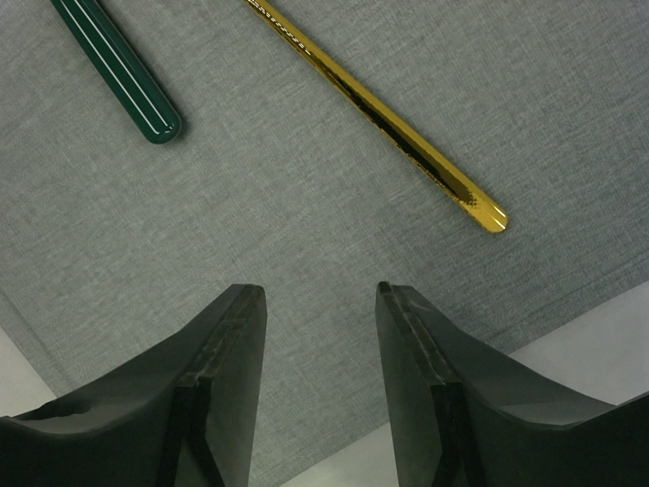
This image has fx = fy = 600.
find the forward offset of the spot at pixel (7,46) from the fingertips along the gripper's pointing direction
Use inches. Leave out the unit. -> 4.4
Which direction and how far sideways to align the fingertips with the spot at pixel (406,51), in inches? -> 1.2 right
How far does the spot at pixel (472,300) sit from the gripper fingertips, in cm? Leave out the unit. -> 10.8
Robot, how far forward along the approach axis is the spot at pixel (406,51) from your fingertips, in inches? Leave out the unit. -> 4.0
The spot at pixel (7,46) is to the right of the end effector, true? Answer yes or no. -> No
